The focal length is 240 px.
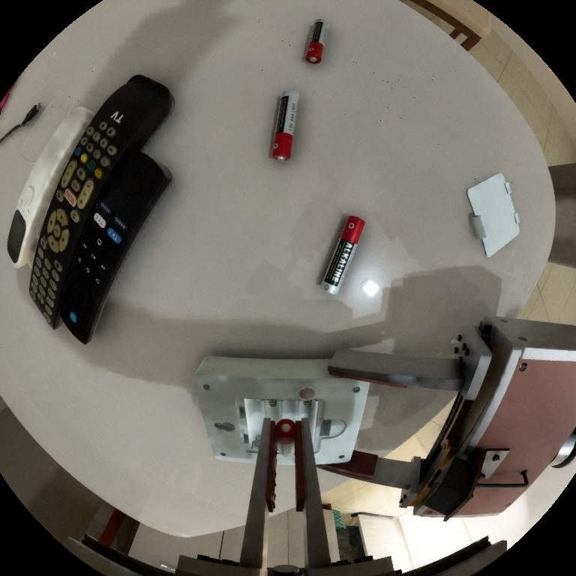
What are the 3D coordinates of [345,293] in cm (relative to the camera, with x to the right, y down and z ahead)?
(3.4, 0.3, 13.5)

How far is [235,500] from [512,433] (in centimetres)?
28.2

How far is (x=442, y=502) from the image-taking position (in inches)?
2.41

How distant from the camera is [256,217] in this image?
0.126 m

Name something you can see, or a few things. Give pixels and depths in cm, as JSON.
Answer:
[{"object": "white battery cover", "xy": [493, 193], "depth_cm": 11.5}, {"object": "large black remote", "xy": [85, 184], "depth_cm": 9.8}, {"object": "small black remote", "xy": [127, 214], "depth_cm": 10.7}]

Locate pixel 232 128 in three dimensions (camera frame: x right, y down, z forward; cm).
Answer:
(-3.2, -9.3, 11.3)

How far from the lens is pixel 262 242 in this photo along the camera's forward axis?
0.129 m

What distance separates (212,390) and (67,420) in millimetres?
287

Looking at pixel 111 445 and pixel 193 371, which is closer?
pixel 193 371

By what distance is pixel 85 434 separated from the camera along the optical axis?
0.182 m

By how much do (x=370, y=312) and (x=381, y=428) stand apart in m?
0.108

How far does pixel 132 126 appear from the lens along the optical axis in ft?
0.305

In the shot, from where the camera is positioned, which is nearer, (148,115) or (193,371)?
(148,115)

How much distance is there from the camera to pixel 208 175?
120 millimetres

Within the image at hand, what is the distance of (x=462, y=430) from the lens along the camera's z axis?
0.313 ft

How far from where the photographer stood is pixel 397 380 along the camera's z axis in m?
0.102

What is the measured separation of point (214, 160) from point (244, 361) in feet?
0.390
